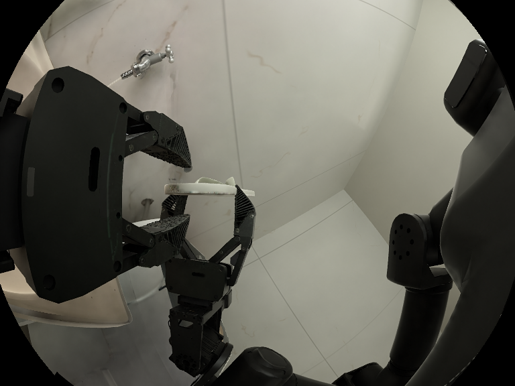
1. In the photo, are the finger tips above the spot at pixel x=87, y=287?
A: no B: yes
B: yes
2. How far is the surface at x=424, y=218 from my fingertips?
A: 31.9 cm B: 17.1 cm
A: 31.9 cm
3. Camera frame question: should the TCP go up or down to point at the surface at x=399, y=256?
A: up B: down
B: down
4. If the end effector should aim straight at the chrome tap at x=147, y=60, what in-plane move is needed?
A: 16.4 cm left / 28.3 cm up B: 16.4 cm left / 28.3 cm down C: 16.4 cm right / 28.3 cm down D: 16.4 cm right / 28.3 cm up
A: 16.4 cm left / 28.3 cm up
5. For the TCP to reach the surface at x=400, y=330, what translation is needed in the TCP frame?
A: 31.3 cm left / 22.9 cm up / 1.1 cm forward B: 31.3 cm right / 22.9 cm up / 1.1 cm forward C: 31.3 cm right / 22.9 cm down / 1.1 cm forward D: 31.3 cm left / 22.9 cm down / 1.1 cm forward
C: 31.3 cm right / 22.9 cm down / 1.1 cm forward
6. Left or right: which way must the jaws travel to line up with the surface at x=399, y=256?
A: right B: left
A: right
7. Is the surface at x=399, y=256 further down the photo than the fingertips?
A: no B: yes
B: yes
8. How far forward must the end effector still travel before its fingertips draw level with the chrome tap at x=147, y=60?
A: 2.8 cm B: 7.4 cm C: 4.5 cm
B: 7.4 cm
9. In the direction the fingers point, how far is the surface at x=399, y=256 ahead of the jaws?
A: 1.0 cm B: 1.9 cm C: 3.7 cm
C: 3.7 cm
